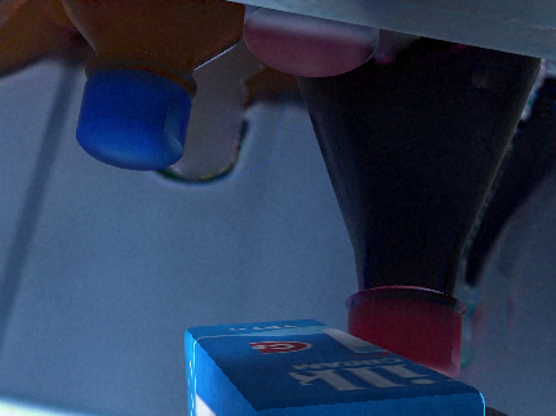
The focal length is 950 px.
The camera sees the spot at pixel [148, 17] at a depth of 27.2 cm.
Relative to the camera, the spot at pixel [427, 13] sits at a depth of 11.0 cm.
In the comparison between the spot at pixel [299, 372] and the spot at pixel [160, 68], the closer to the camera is the spot at pixel [299, 372].
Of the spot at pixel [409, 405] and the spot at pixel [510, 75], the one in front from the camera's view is the spot at pixel [409, 405].
